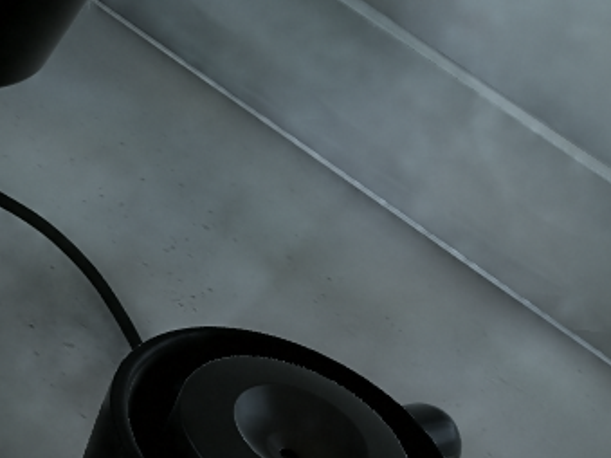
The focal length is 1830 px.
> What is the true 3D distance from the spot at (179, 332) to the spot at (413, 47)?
53.2 cm.
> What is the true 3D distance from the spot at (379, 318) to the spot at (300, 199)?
11.6 cm.
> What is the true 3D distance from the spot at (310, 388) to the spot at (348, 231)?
49.8 cm.
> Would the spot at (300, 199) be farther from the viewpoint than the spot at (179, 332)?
Yes.
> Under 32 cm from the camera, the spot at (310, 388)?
No.
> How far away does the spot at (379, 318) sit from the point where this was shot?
107.6 cm.
